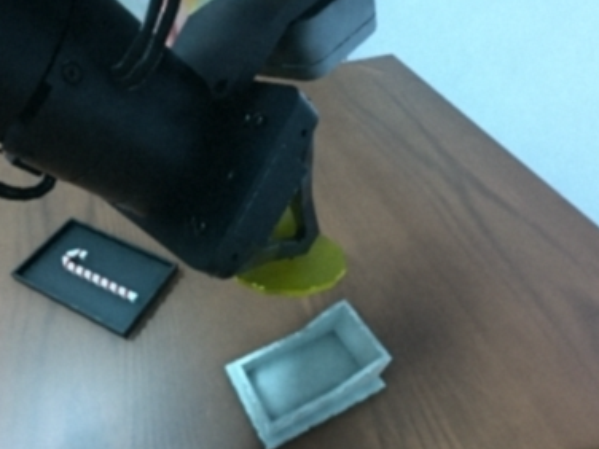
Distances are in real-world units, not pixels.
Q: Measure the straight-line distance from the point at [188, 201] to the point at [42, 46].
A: The distance is about 2.4 in.
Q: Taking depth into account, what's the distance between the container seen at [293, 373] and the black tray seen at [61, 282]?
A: Estimated: 9.7 in.
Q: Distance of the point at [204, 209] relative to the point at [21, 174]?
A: It comes to 18.3 in.
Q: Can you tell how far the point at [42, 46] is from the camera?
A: Depth: 3.3 in.
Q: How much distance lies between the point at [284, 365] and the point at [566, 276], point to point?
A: That's roughly 12.0 in.
